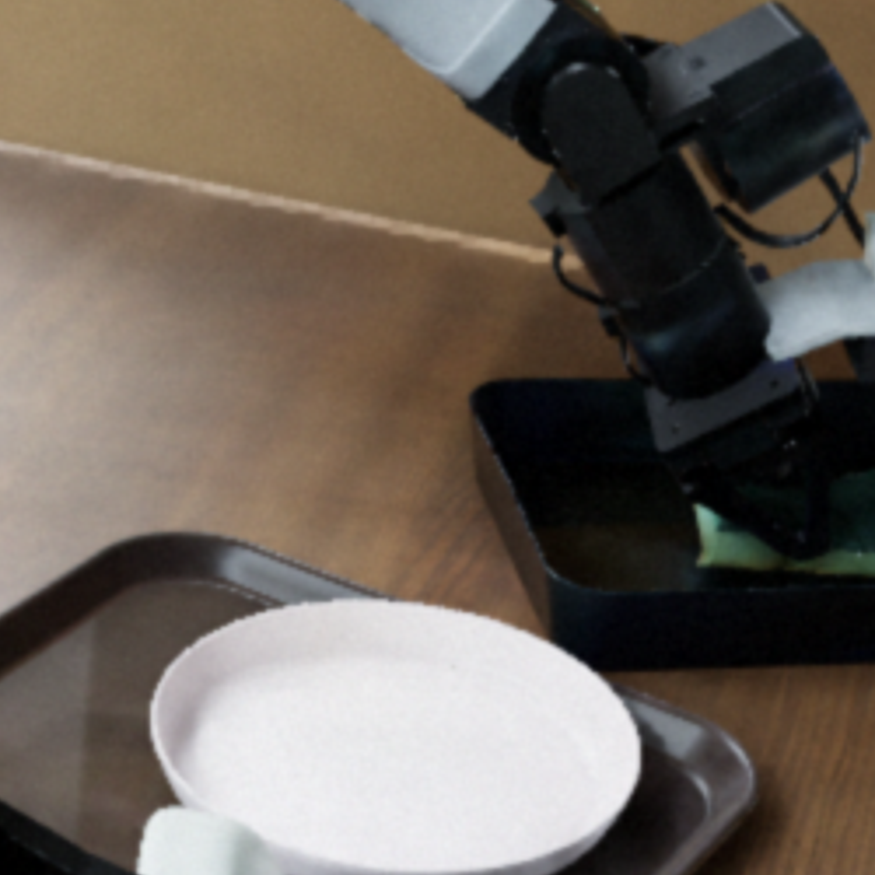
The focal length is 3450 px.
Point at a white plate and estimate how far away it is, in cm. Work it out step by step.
Position in the image: (362, 792)
Endpoints: (158, 752), (640, 752)
Span in pixels = 640 - 158 = 482 px
Physical span ~ 18.2 cm
Distance from the camera = focal length * physical span / span in pixels = 3450 * 18.2 / 482 = 130.3 cm
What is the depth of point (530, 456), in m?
1.552
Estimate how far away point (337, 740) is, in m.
1.326
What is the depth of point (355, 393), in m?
1.601
